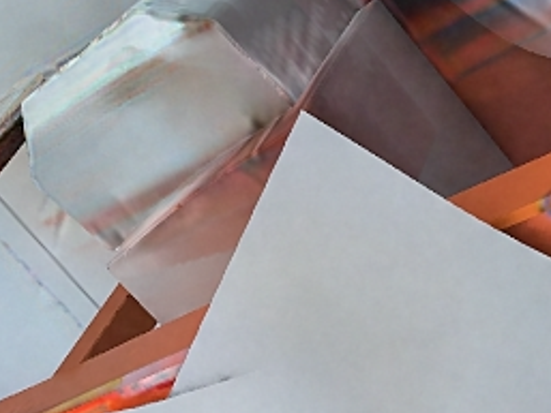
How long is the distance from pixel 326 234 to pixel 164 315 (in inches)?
30.90

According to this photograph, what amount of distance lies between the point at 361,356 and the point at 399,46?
0.801m

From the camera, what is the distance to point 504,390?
373 mm

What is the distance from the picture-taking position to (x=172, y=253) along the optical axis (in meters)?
1.084

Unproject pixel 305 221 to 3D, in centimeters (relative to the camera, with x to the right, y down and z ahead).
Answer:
(1.0, 0.5, 36.5)

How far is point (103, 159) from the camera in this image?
1122mm

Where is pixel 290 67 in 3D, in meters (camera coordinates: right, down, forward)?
(0.015, -0.128, 1.049)

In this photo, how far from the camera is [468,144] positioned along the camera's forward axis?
116.6cm

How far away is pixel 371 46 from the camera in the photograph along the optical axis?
1110 mm

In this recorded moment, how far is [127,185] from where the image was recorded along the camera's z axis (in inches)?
44.65

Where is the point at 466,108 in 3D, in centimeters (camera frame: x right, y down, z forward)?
(20.4, -10.6, 120.0)

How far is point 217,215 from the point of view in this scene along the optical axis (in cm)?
104.1

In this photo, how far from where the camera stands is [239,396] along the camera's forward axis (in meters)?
0.420

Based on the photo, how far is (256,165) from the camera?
997 millimetres
